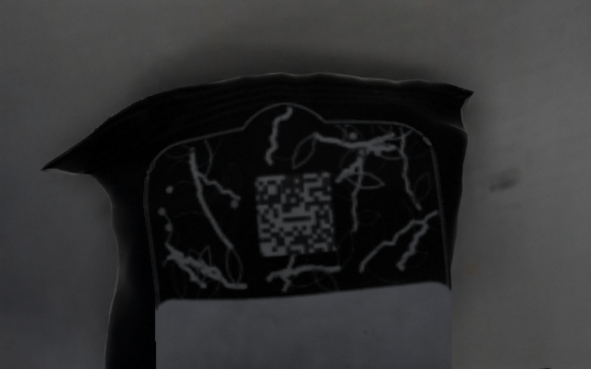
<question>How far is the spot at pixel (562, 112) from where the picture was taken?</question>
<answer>118 millimetres</answer>
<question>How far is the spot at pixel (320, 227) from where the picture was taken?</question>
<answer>89 millimetres</answer>
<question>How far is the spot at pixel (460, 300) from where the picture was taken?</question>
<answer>135 millimetres</answer>
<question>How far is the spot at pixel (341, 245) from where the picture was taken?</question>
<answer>89 millimetres</answer>
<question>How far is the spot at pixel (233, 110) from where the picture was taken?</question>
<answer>95 millimetres</answer>
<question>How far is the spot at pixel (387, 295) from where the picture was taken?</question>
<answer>90 millimetres</answer>
